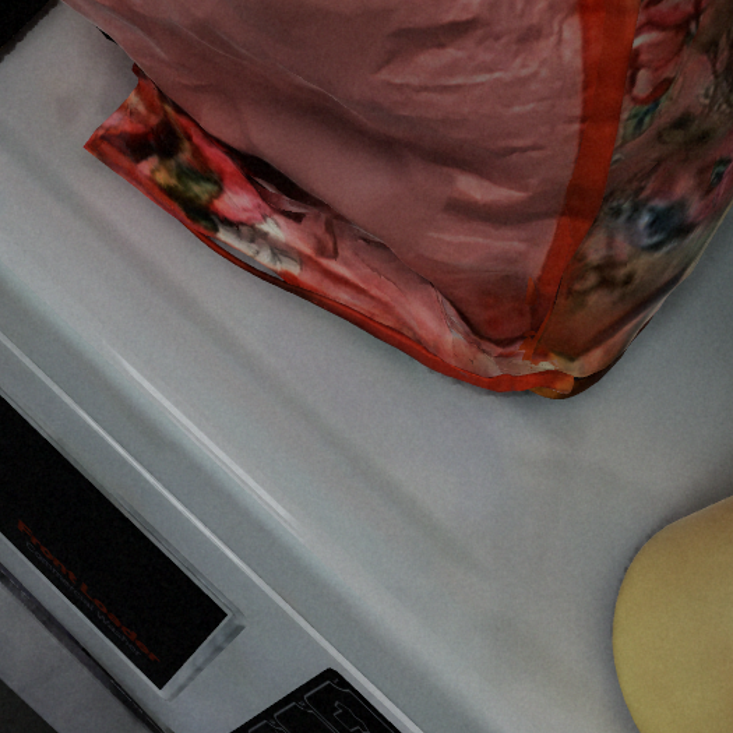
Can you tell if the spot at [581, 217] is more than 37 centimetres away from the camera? no
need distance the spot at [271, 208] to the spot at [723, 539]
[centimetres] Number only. 17.2
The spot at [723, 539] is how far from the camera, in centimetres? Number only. 21.7
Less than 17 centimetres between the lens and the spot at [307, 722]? no
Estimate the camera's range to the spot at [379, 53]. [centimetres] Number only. 17.9
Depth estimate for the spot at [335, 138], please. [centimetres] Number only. 23.8
